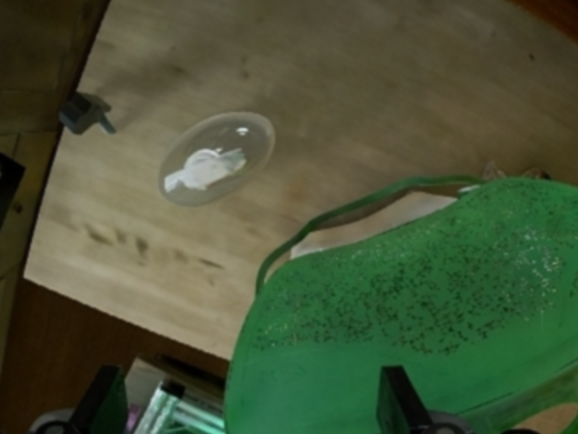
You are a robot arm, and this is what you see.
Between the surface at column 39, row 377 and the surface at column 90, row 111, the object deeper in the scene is the surface at column 39, row 377.
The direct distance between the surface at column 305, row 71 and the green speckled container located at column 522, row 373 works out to 18.0 inches.
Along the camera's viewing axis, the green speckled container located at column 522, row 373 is 7.3 inches out.
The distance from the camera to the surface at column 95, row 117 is 19.8 inches.
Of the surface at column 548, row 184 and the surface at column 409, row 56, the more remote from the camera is the surface at column 409, row 56.
